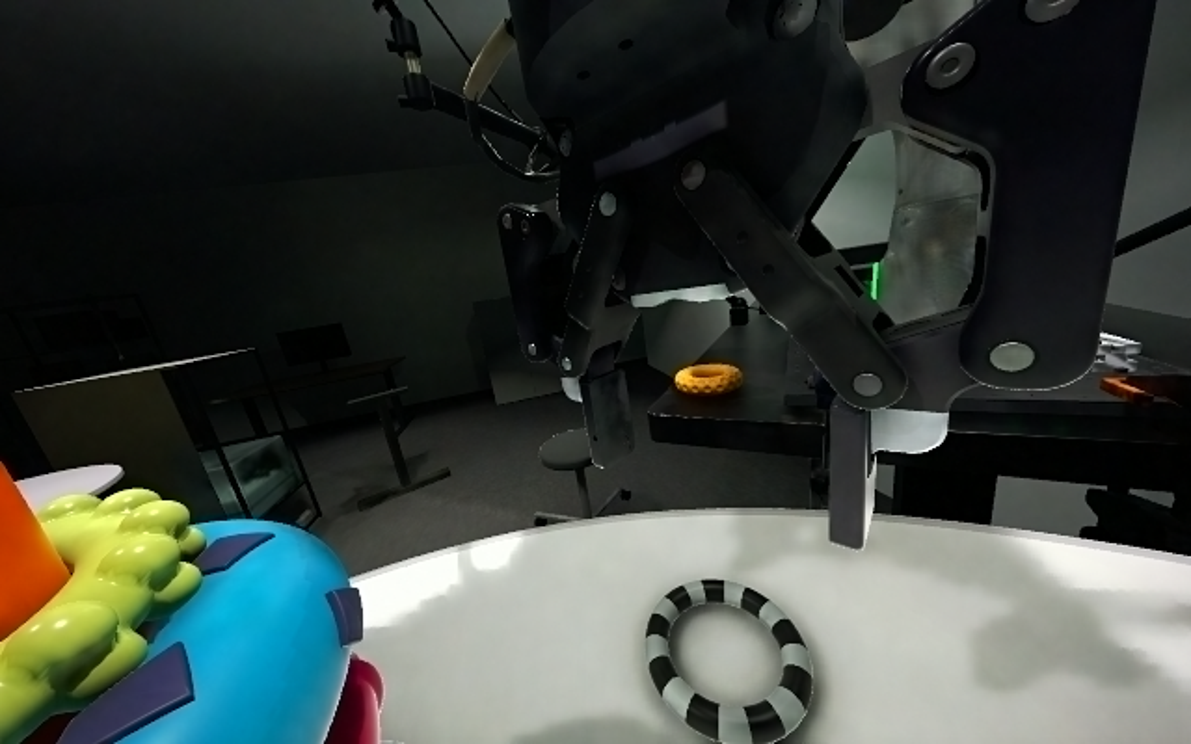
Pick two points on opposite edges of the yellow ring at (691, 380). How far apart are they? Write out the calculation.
Actual size ≈ 8.3 cm
Edges: (675, 380), (742, 380)
Apparent size = 742 − 675 = 67 px
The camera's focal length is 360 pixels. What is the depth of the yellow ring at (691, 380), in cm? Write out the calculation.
Depth = focal length × actual size / apparent size = 360 × 8.3 / 67 = 44.6 cm
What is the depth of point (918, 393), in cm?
7.1
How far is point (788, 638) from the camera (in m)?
0.134
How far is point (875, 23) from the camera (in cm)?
12.0
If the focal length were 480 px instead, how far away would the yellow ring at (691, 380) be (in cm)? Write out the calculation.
Depth = focal length × actual size / apparent size = 480 × 8.3 / 67 = 59.5 cm
